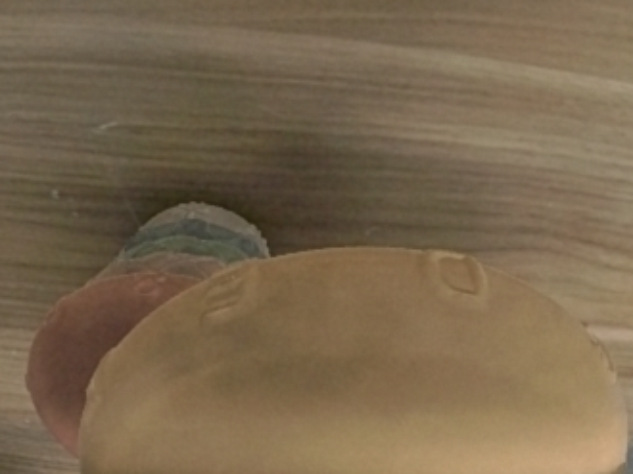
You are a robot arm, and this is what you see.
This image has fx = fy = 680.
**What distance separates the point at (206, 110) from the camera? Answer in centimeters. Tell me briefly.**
The camera sees the point at (206, 110) at a depth of 21.6 cm.

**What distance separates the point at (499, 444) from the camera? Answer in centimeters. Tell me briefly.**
The camera sees the point at (499, 444) at a depth of 9.1 cm.

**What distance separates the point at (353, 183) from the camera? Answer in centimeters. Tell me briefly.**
The camera sees the point at (353, 183) at a depth of 23.1 cm.

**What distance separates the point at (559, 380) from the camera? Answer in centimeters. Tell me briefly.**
The camera sees the point at (559, 380) at a depth of 8.5 cm.

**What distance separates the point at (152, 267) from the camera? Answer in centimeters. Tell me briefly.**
The camera sees the point at (152, 267) at a depth of 18.0 cm.

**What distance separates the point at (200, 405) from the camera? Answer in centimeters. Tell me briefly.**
The camera sees the point at (200, 405) at a depth of 8.6 cm.

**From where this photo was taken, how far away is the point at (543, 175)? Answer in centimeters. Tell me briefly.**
Along the camera's viewing axis, the point at (543, 175) is 22.9 cm out.

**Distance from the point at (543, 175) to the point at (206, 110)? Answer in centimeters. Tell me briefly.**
Measured in 3D, the distance from the point at (206, 110) to the point at (543, 175) is 11.8 cm.

